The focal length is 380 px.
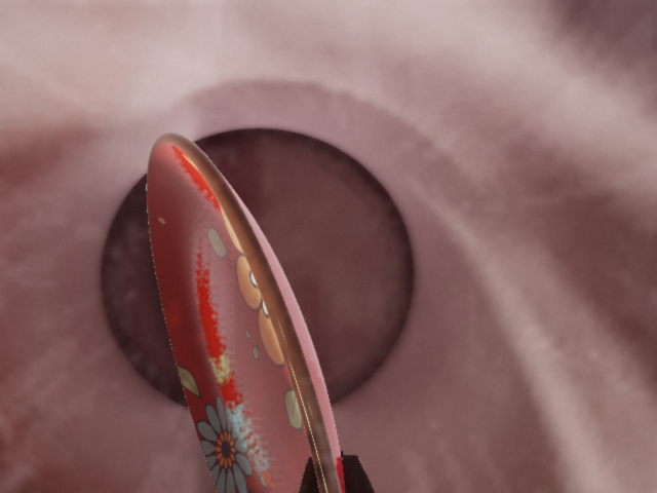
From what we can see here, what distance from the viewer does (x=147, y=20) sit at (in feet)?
0.227

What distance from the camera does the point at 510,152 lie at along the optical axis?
96 millimetres

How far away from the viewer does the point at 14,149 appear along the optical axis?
0.100 metres

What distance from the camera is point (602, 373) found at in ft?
0.367

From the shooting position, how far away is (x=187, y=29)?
0.247 feet

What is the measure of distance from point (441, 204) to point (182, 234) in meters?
0.114

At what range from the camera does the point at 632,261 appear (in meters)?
0.088

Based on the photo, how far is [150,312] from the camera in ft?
0.735

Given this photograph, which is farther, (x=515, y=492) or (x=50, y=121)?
(x=515, y=492)

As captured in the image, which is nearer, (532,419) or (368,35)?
(368,35)

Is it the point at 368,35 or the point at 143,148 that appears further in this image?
the point at 143,148

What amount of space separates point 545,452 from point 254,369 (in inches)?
4.19

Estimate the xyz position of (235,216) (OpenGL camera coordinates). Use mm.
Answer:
(-18, 6, -74)

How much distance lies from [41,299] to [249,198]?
109 millimetres

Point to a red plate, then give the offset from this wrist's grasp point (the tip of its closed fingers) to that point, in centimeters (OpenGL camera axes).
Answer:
[281, 407], offset (-1.5, 0.6, -2.2)

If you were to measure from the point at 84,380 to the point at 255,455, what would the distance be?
0.101 m

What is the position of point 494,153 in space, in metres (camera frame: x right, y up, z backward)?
(0.045, 0.025, -0.102)

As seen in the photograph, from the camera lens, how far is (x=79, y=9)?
0.201 ft
